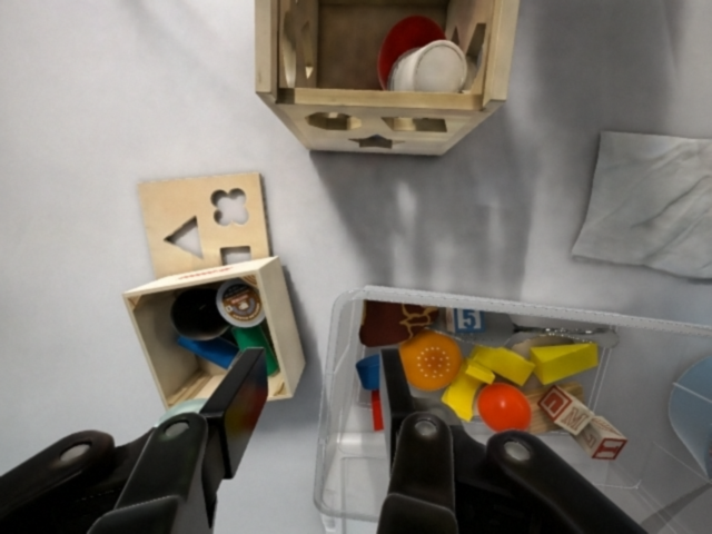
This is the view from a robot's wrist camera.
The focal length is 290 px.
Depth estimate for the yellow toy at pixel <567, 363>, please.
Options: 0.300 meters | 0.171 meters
0.300 meters
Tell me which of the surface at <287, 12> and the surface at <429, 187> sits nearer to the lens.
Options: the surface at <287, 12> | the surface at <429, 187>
the surface at <287, 12>
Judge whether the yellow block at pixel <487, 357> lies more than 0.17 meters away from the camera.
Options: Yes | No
Yes
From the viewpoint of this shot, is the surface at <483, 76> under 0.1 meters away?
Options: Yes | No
No
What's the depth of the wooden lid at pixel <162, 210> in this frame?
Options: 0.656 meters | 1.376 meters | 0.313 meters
0.313 meters
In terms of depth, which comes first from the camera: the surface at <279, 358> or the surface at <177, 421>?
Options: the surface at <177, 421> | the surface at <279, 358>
the surface at <177, 421>
